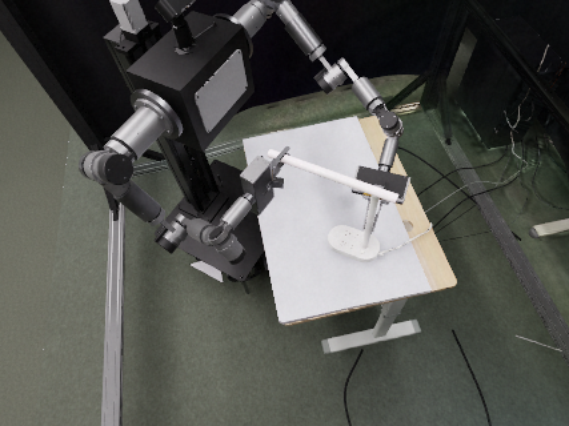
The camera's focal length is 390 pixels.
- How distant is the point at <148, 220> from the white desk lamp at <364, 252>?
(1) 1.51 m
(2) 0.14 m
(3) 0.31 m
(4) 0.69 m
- (4)
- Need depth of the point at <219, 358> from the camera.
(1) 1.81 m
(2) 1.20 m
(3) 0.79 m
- (1)
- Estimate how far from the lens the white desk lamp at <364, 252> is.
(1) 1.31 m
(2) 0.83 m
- (1)
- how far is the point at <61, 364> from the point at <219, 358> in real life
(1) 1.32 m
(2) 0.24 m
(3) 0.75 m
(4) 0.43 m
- (3)
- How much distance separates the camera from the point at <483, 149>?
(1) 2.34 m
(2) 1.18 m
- (1)
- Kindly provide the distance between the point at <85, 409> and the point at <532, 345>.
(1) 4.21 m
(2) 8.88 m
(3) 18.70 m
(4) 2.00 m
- (4)
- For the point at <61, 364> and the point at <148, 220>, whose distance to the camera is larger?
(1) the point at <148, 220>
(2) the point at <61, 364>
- (2)
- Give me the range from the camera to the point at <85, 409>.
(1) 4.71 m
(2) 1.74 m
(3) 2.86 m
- (2)
